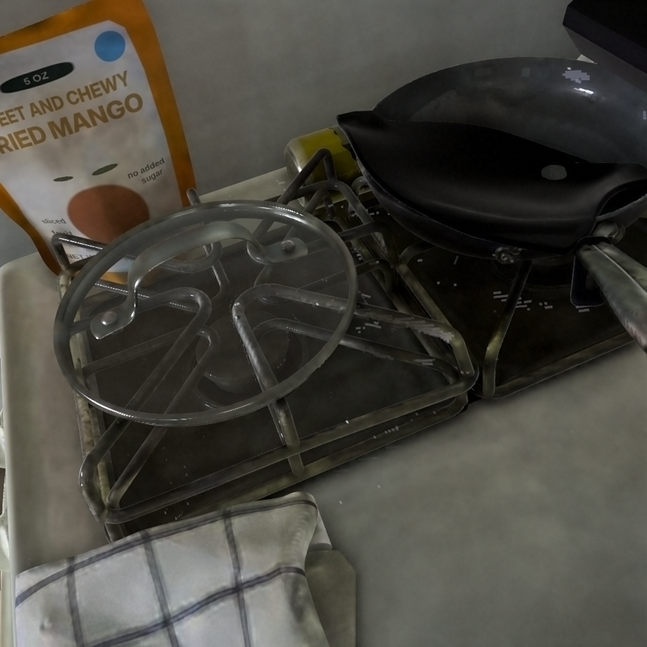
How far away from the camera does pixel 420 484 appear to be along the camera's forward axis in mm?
365

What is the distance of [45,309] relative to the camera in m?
0.506

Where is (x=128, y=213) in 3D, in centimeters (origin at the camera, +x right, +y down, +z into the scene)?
(-13.8, -7.8, 47.6)

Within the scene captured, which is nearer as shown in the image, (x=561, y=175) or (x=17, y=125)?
(x=17, y=125)

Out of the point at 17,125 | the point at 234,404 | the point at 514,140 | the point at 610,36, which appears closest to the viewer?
the point at 610,36

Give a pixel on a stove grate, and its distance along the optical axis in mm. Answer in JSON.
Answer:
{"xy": [99, 512], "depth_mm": 331}

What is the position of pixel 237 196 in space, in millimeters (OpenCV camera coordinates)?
(-71, -105, 561)

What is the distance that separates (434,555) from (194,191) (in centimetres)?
27.9

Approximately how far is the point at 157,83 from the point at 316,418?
0.778ft

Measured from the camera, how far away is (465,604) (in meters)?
0.318

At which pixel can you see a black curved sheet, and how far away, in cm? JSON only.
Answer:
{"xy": [493, 206], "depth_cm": 39.5}

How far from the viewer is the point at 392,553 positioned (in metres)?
0.341

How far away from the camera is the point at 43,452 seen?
40.4 centimetres

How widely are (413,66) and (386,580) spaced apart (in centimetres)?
45.1

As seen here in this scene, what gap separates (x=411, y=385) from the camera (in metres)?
0.422

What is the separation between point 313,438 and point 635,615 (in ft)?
0.557

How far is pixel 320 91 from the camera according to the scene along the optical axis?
23.06 inches

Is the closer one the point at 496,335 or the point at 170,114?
the point at 496,335

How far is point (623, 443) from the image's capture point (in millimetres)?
364
